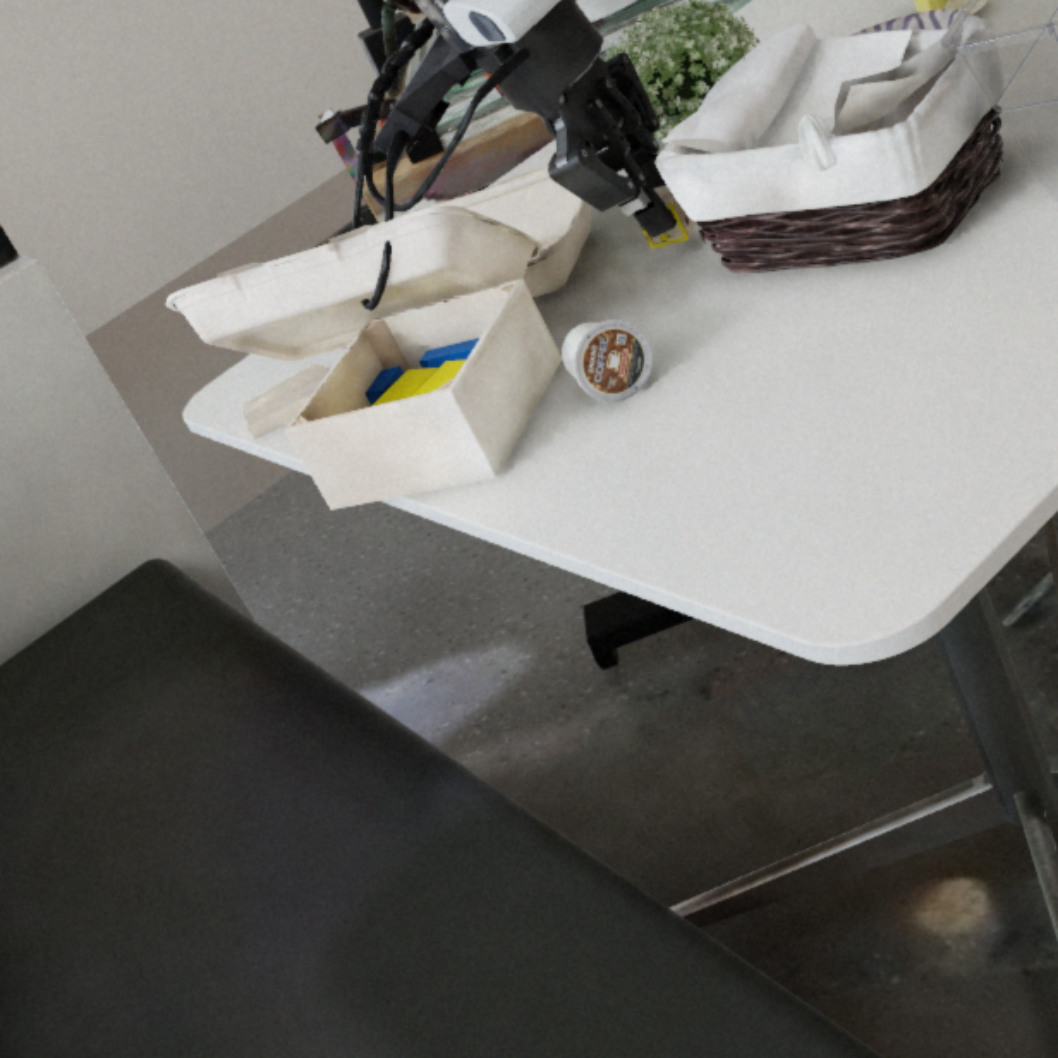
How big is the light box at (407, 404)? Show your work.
Real size ≈ 18.2 cm
Opposite edges: (288, 438), (559, 363)
Size in pixels = √((559 - 288)² + (438 - 363)²) = 281 px
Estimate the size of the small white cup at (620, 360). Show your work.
Real size ≈ 5.5 cm
Opposite edges: (563, 360), (652, 360)
Size in pixels = 652 - 563 = 89 px
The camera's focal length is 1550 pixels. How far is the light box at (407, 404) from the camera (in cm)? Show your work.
Distance from the camera = focal length × real size / size in pixels = 1550 × 18.2 / 281 = 100.4 cm
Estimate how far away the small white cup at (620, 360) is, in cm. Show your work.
Distance from the camera = focal length × real size / size in pixels = 1550 × 5.5 / 89 = 95.8 cm
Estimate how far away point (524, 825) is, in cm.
104.4
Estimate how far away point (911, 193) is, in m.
0.893
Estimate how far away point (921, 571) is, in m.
0.674
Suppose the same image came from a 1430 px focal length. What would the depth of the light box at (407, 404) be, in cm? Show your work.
Distance from the camera = focal length × real size / size in pixels = 1430 × 18.2 / 281 = 92.6 cm
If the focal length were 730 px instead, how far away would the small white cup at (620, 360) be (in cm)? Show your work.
Distance from the camera = focal length × real size / size in pixels = 730 × 5.5 / 89 = 45.1 cm
